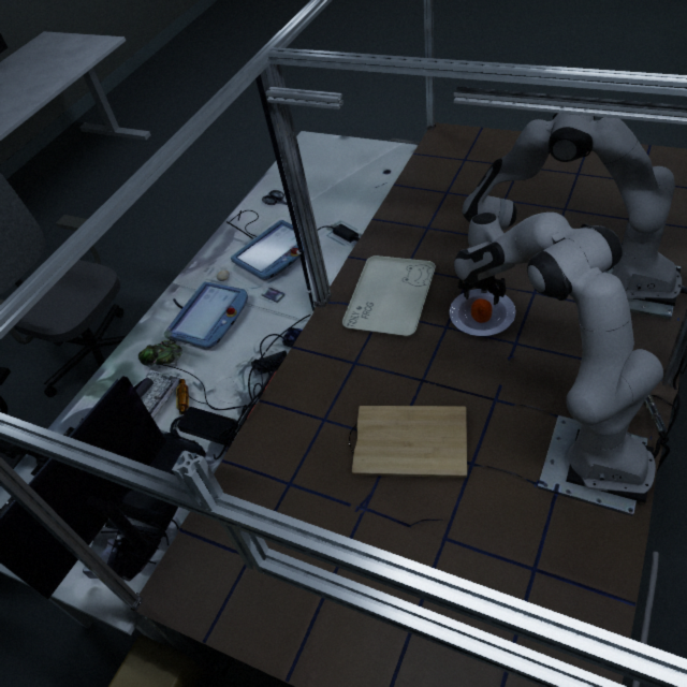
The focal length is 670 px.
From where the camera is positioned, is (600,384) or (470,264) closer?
(600,384)

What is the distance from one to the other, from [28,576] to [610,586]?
57.13 inches

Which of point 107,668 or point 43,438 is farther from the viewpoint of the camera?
point 107,668

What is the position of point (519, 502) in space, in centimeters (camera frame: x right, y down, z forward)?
(48.0, 43.6, 182.1)

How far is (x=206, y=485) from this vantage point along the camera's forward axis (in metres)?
0.858

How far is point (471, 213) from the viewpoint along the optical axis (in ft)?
7.365

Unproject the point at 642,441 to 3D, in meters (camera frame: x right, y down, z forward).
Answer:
(0.841, 0.276, 1.872)

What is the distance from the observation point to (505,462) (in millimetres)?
1909

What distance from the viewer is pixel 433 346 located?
2.231 metres

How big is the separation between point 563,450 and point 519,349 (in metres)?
0.403

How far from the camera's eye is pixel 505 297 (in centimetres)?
227.9

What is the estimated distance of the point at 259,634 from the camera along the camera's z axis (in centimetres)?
168.6

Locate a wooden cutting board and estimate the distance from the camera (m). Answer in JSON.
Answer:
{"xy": [429, 449], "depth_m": 1.950}

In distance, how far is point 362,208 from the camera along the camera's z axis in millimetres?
2910

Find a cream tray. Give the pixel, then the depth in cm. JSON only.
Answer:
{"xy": [396, 311], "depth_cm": 235.3}

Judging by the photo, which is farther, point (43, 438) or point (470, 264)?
point (470, 264)

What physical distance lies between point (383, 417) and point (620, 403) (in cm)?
73.1

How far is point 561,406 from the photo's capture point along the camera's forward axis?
2.005 metres

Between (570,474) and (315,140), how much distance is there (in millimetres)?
2183
